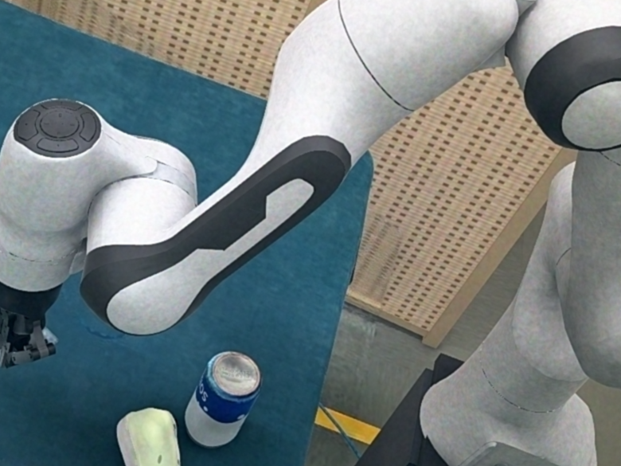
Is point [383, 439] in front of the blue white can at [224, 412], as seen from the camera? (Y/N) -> N
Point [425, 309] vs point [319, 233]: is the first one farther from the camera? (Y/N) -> Y
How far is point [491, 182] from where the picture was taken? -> 2.05 meters
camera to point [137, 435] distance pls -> 1.17 meters
